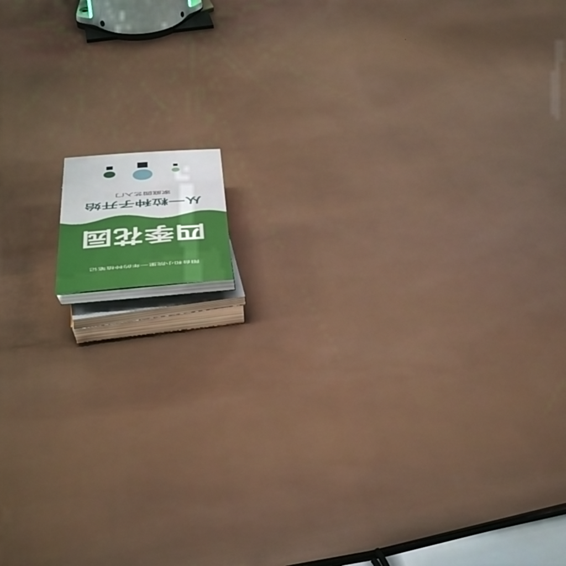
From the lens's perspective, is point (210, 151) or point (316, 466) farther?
point (210, 151)

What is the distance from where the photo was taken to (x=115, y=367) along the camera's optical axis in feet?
3.34

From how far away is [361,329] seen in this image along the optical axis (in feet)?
3.46

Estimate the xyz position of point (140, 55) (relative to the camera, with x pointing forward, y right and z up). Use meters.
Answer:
(1.509, -0.202, 0.323)

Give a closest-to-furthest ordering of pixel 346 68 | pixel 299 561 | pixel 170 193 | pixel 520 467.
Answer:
pixel 299 561 < pixel 520 467 < pixel 170 193 < pixel 346 68

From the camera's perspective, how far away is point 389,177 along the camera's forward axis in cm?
126.0

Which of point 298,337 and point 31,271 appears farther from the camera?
point 31,271

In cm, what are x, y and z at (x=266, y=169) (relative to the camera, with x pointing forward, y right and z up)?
(127.7, -2.0, 13.6)

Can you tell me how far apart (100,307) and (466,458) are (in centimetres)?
37.6

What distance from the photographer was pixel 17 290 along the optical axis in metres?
1.11

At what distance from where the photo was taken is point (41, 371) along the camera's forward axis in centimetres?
101.6

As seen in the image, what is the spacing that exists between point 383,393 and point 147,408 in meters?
0.22

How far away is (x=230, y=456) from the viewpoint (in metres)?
0.93

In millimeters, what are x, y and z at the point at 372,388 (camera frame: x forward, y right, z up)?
(991, 83, -98)

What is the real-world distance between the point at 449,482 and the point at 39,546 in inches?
13.53

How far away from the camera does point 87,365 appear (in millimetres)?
1022

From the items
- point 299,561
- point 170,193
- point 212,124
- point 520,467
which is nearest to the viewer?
point 299,561

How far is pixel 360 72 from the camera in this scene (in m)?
1.46

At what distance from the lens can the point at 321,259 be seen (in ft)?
3.75

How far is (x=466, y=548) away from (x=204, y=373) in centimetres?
30.0

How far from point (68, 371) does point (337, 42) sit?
0.73 metres

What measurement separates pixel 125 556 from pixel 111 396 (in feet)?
0.59

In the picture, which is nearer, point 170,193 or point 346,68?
point 170,193
